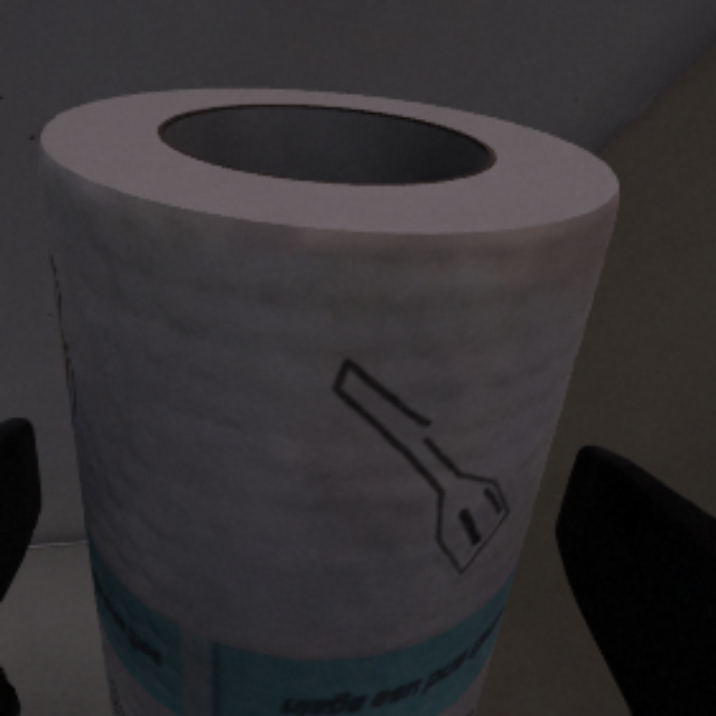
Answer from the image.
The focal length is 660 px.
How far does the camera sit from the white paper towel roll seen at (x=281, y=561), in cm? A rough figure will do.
8 cm
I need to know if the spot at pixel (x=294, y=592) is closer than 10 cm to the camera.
Yes
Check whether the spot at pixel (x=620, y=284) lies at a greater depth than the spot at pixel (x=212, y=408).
Yes
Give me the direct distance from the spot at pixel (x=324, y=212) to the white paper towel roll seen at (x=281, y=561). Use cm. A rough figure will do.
4 cm
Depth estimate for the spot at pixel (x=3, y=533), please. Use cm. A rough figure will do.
11 cm
